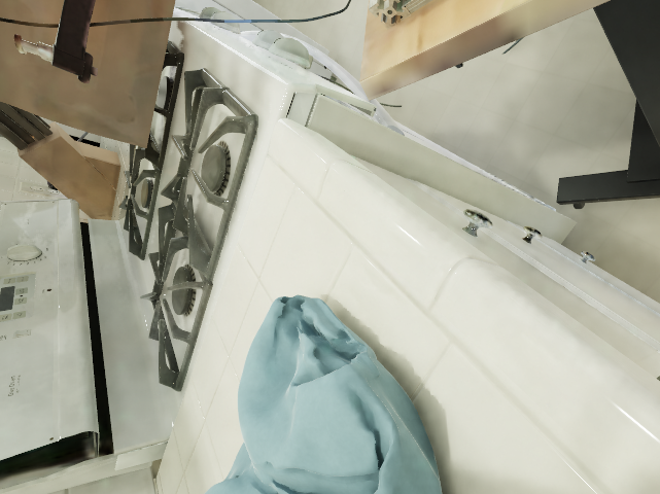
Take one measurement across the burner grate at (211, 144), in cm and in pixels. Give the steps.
Physical size ≈ 23.1 cm
Endpoints: (188, 252), (224, 85)
Apparent size = √((224 - 188)² + (252 - 85)²) = 171 px
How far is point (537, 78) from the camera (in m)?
1.110
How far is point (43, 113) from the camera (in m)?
0.586
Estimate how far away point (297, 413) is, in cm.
20.0
